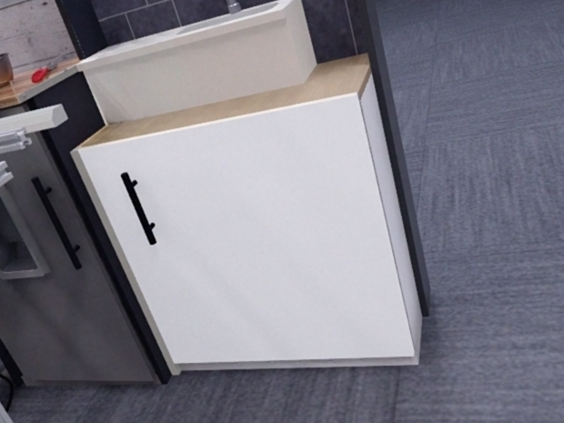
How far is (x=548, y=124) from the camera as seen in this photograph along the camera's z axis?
172.4 centimetres

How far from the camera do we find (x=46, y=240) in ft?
3.29

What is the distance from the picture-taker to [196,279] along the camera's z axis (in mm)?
1023

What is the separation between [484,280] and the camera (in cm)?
116.7

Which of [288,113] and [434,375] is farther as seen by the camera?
[434,375]

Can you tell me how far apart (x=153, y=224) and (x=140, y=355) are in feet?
0.88

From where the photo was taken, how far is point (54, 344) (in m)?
1.14

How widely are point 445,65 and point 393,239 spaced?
1.77 meters

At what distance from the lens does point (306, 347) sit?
1037mm

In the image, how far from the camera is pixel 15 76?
109.1cm

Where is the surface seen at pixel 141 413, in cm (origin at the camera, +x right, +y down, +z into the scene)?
(-26.1, 37.4, 108.3)

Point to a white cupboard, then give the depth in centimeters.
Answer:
[264, 263], 96.9 centimeters

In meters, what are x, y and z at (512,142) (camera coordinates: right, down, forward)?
(0.636, -0.191, 1.681)

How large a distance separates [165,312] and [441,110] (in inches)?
52.74

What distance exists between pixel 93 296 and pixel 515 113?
1.40 meters

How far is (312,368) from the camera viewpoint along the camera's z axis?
1.07 metres

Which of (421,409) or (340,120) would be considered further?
(421,409)
